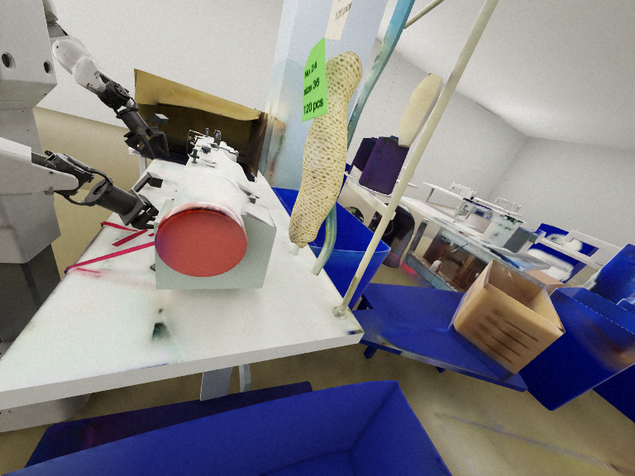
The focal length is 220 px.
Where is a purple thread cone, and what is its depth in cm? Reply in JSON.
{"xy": [384, 151], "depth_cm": 47.2}
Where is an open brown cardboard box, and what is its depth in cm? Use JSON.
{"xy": [492, 316], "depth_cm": 109.3}
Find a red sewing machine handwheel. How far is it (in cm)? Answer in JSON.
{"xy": [210, 248], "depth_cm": 35.8}
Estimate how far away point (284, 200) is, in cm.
154.4
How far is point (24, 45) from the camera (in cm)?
46.5
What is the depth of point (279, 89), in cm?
135.7
